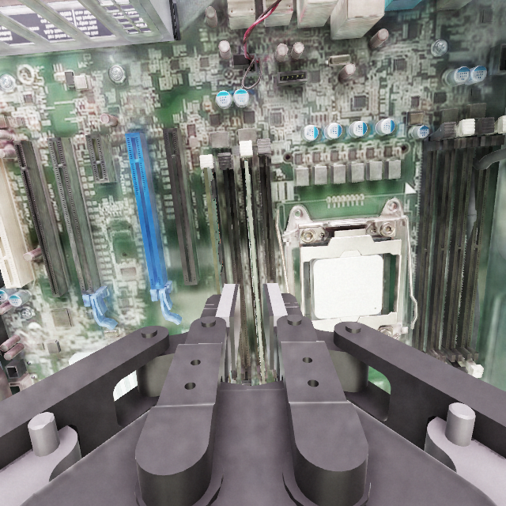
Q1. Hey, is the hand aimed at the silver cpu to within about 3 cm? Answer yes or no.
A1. No.

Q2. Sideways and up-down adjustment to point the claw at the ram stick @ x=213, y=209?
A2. 2.0 cm left, 4.0 cm up.

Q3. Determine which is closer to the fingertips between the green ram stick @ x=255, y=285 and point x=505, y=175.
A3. The green ram stick @ x=255, y=285.

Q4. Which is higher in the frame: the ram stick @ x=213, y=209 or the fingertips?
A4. The ram stick @ x=213, y=209.

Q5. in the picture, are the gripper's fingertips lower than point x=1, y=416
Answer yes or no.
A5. No.

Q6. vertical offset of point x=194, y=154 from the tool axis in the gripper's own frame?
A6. 6.8 cm up.

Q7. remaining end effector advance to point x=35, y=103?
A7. 5.7 cm.

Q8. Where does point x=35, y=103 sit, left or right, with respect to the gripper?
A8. Left.

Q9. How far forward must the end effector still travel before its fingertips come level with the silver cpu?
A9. 5.2 cm.

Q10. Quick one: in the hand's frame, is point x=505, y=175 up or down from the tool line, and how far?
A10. 5.7 cm up.

